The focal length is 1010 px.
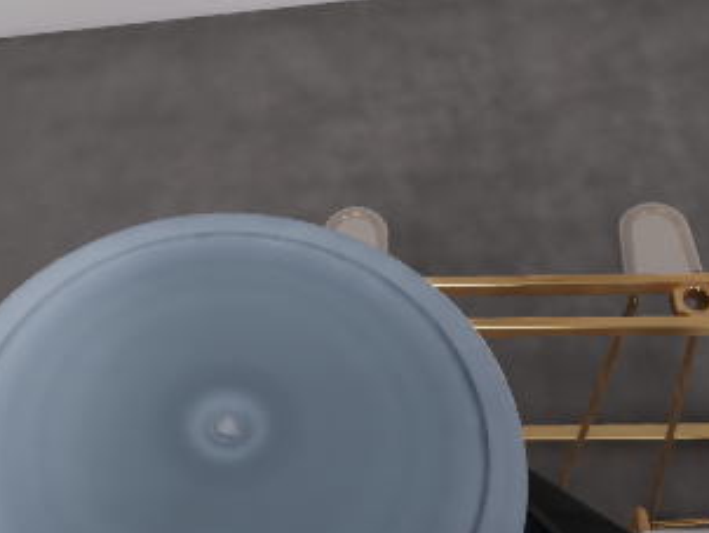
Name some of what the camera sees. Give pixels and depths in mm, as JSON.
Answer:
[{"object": "gold cup holder", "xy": [644, 235], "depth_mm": 288}]

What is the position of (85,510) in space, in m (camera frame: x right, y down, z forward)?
(-0.024, 0.022, 0.091)

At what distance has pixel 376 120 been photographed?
0.52m

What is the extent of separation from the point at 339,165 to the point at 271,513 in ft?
1.37

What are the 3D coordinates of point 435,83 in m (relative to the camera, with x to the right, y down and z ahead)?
(0.042, -0.096, 0.534)

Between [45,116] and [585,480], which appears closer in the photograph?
[585,480]

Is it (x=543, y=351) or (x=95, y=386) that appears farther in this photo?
(x=543, y=351)

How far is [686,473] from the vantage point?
0.40 m

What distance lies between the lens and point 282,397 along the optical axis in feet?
0.33

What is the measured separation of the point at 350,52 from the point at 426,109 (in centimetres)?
6.1

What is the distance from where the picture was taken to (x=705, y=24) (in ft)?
1.79

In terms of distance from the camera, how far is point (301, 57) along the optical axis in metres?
0.55

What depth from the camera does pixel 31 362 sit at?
0.330 feet

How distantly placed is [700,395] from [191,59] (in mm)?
314

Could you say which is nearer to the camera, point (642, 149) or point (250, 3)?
point (642, 149)

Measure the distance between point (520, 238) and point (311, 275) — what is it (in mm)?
367

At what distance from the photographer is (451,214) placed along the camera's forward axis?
0.48m

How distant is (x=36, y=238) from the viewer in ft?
1.60
